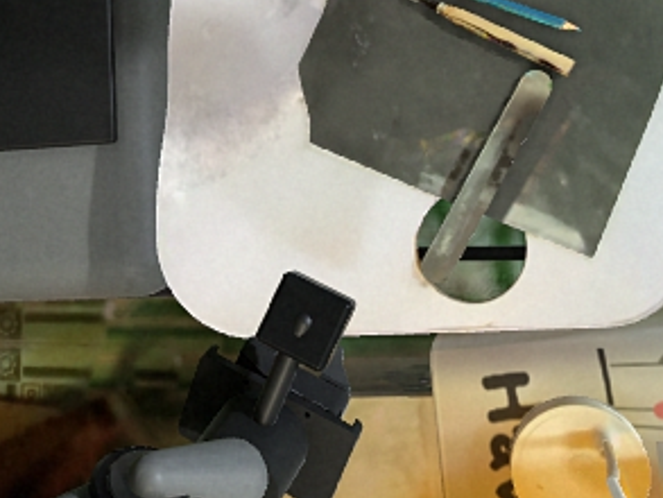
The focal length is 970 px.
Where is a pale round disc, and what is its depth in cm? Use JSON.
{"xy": [580, 451], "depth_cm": 69.6}
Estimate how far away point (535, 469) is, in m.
0.701
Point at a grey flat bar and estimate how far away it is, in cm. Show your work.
Position in the image: (444, 245)
Edges: (429, 280), (542, 72)
Apparent span = √((542 − 429)² + (280 − 72)²) = 237 px
True span ≈ 17.7 cm
Depth = focal length × true span ÷ apparent span = 970 × 17.7 ÷ 237 = 72.4 cm
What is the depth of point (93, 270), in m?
0.858
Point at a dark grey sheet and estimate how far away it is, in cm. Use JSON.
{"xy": [360, 55], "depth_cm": 75.9}
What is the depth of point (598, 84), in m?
0.720
